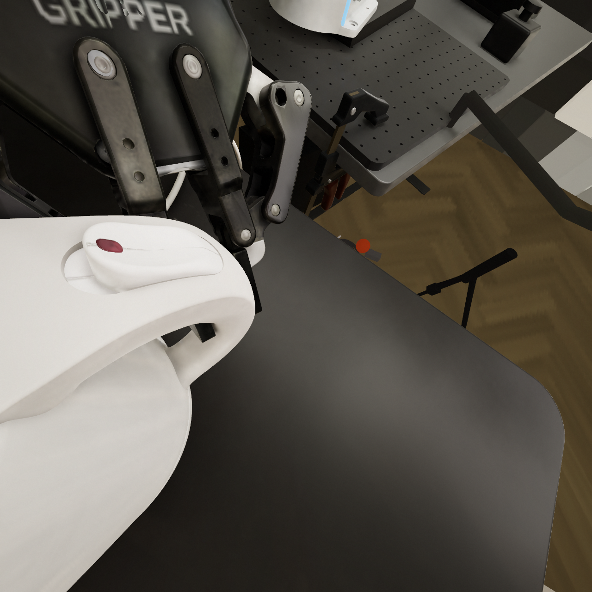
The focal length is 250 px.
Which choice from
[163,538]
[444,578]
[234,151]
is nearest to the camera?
[234,151]

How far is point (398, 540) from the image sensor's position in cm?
23.8

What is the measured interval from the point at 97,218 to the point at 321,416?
264 mm

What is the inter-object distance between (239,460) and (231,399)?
55 mm

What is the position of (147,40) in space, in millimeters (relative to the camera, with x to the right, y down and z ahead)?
(-45, -77, 75)

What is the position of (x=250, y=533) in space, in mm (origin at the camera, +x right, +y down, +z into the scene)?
(-40, 211, 220)

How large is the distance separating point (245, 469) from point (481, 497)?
254 mm

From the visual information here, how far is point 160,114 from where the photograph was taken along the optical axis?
8.2 cm

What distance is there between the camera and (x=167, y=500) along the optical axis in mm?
218

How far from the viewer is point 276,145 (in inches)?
4.44

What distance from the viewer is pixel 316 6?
38.1cm

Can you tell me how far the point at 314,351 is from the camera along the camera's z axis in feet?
0.957

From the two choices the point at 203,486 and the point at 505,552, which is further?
the point at 505,552

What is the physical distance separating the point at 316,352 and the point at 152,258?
250mm

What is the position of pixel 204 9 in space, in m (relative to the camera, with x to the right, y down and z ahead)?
(-0.030, -0.093, 0.080)

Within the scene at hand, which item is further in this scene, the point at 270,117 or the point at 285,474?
the point at 285,474

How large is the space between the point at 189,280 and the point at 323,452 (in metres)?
0.256

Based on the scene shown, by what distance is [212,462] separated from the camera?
234mm

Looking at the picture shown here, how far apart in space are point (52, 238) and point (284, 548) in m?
0.293

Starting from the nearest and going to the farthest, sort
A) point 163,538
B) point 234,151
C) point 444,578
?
point 234,151
point 163,538
point 444,578

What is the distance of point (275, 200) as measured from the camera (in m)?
0.116

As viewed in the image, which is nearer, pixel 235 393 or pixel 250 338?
pixel 235 393

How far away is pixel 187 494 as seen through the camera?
22.2cm
